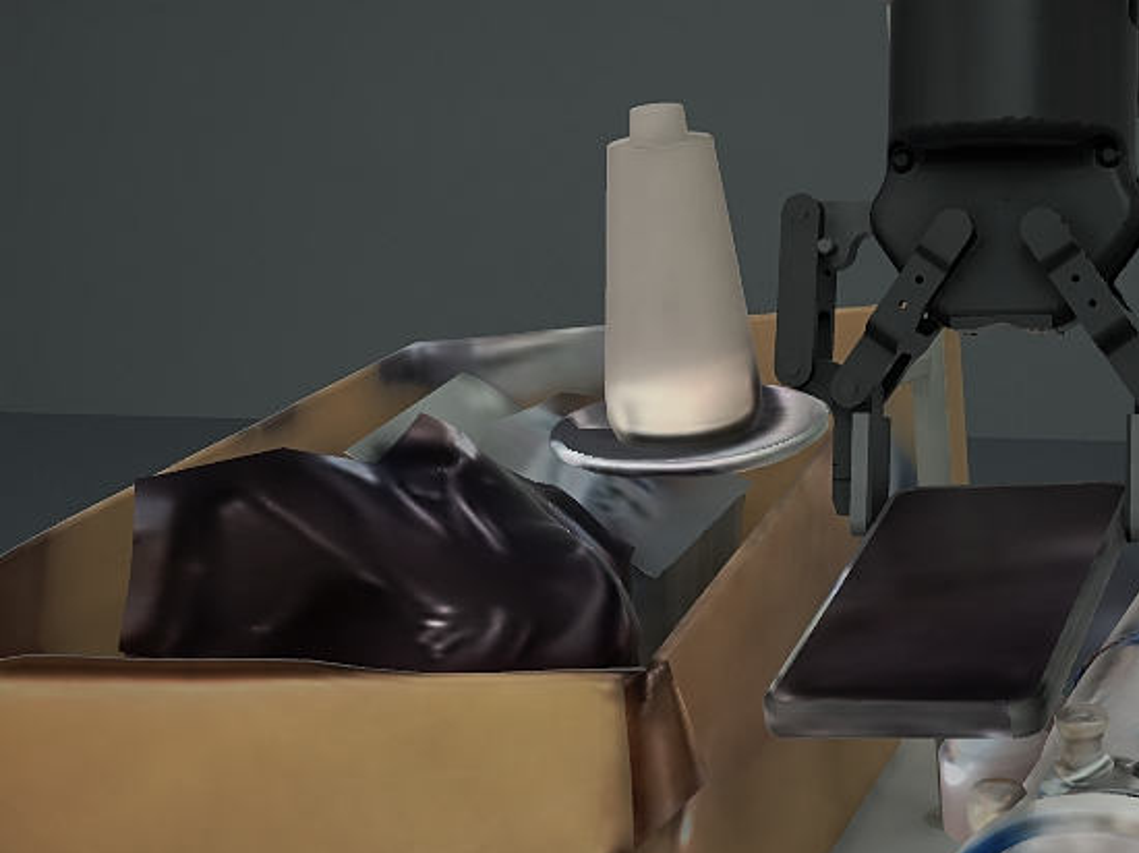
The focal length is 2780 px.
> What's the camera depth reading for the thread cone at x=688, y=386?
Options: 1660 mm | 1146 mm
1146 mm
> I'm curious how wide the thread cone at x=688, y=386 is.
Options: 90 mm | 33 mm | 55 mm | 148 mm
55 mm
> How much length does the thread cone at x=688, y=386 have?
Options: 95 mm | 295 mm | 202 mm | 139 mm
139 mm
